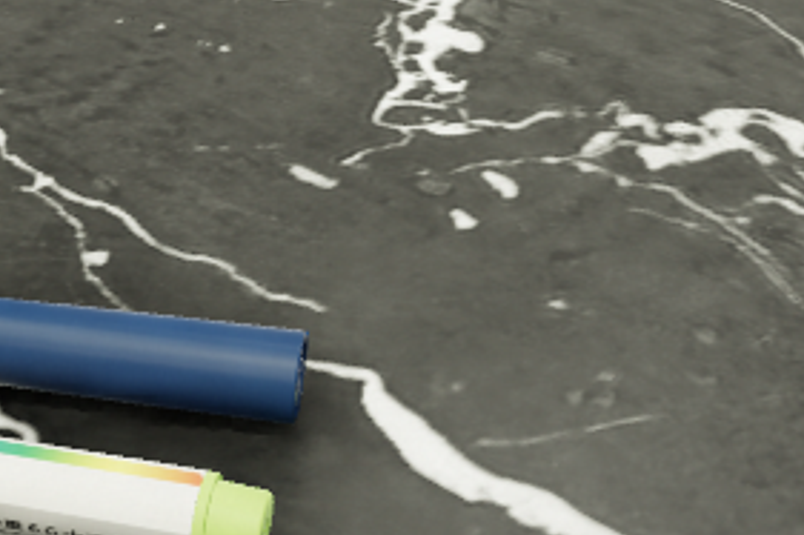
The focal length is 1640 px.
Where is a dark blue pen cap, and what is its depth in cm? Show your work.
Location: (64, 364)
Opposite edges: (129, 403), (140, 312)
Span in pixels = sqrt((140 - 129)^2 + (403 - 312)^2) = 92 px
True span ≈ 1.1 cm
Distance = focal length * true span / span in pixels = 1640 * 1.1 / 92 = 19.6 cm
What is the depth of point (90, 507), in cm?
17.8
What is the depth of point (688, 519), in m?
0.197
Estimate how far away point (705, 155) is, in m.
0.259
